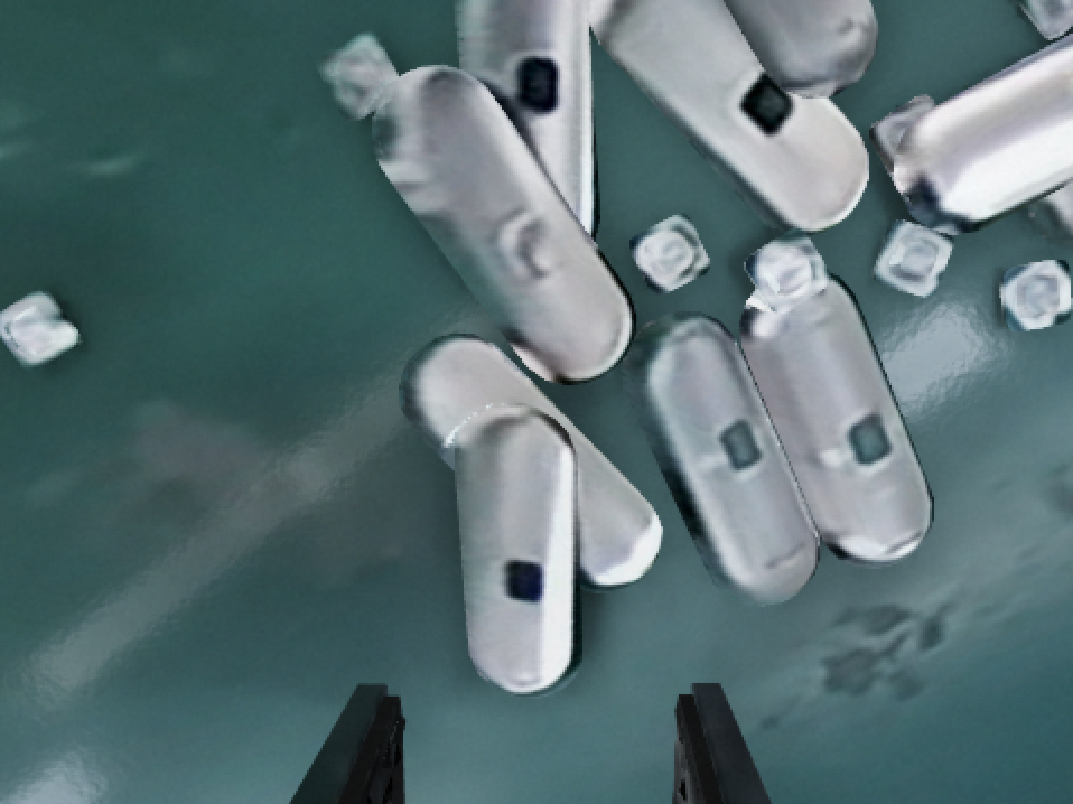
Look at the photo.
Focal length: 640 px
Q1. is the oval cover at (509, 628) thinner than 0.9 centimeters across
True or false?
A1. False

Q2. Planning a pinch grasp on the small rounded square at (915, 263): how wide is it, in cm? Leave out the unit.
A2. 1.1

